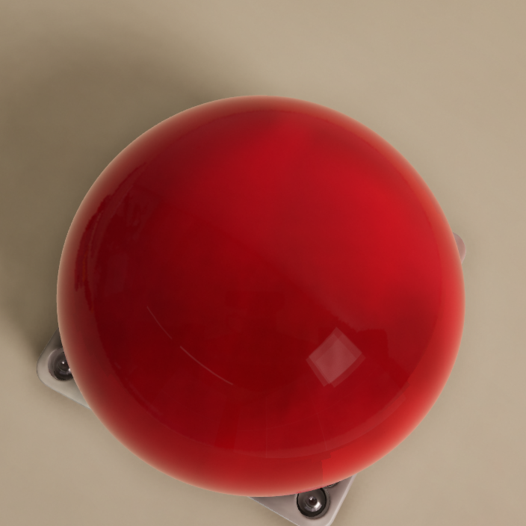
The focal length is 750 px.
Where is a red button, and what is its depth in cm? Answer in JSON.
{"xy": [242, 359], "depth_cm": 13.6}
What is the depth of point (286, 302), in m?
0.14
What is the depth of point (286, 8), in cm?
23.9
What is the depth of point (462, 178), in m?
0.23
